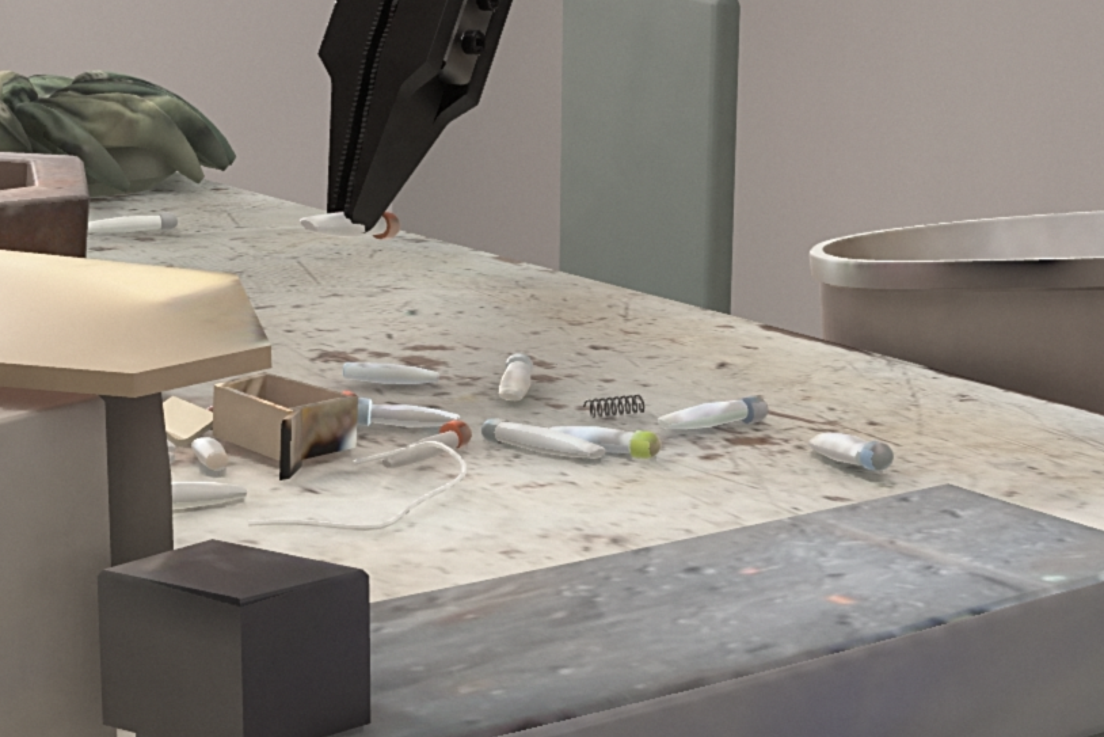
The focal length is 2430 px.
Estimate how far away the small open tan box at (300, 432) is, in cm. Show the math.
Physical size ≈ 3.1 cm
Edge pixels: (213, 410), (354, 447)
Size in pixels = √((354 − 213)² + (447 − 410)²) = 146 px
Depth = focal length × physical size / size in pixels = 2430 × 3.1 / 146 = 51.6 cm
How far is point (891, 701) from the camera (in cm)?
32.9
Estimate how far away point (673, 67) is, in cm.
238.9
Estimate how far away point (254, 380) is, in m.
0.521
